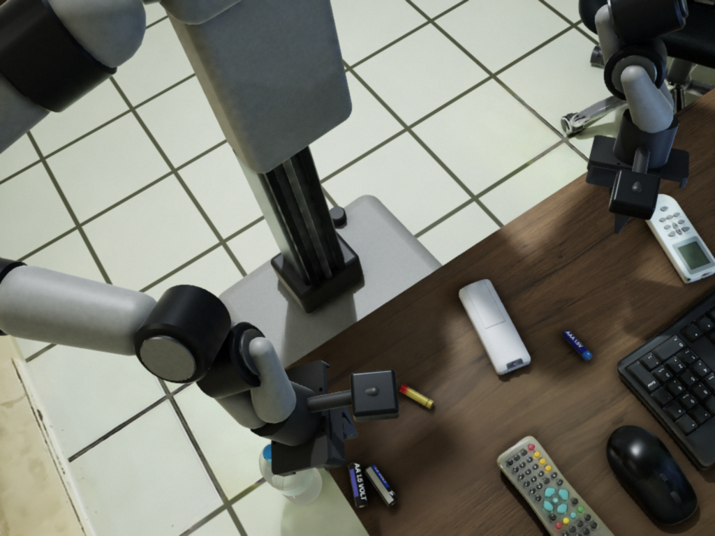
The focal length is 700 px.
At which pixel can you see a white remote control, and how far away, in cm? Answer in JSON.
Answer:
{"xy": [500, 353], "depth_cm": 84.8}

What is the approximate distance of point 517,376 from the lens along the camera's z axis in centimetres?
85.2

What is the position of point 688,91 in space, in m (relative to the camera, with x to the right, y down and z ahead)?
(0.846, -0.453, 1.779)

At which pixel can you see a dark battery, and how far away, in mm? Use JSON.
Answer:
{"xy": [360, 495], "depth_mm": 795}

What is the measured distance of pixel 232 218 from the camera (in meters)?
1.930

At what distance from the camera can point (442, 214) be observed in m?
1.843

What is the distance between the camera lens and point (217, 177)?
2006 millimetres

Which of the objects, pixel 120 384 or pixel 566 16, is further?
pixel 566 16

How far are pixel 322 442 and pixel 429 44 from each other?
5.702 feet

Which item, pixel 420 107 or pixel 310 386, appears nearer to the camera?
pixel 310 386

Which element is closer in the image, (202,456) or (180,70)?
(202,456)

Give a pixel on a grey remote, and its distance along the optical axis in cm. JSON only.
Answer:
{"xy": [556, 498], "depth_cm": 75.4}

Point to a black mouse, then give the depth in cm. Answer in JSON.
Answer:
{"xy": [634, 460], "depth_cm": 75.3}

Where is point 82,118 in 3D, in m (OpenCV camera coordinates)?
(-0.868, -0.470, 2.192)

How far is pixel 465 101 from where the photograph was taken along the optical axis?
2015mm

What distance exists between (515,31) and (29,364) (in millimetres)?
1678

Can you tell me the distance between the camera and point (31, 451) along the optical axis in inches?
63.39

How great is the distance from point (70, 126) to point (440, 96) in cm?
115.7

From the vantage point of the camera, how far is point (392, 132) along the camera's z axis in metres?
1.997

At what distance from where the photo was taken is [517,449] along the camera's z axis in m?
0.787

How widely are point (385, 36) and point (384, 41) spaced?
0.021 metres
